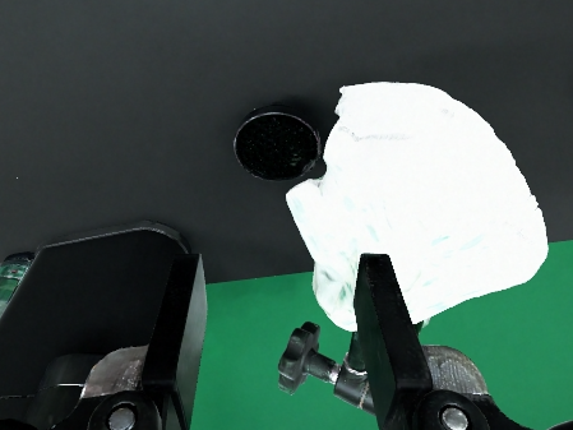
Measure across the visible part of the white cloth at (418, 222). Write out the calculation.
Actual size: about 16.8 cm
Endpoints: (377, 83), (445, 309)
Size in the image = sqrt((445 - 377)^2 + (309 - 83)^2) = 236 px
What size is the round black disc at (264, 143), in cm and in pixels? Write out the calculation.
Actual size: about 8.8 cm
Endpoints: (233, 143), (319, 143)
Size in the image = 319 - 233 = 86 px
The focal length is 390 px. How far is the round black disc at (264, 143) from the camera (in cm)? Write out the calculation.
Distance from the camera = focal length * actual size / size in the image = 390 * 8.8 / 86 = 39.9 cm
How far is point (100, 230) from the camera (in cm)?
56.8
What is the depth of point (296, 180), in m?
0.477
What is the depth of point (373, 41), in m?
0.347
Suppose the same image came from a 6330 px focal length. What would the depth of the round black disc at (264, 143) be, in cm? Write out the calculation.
Distance from the camera = focal length * actual size / size in the image = 6330 * 8.8 / 86 = 647.7 cm
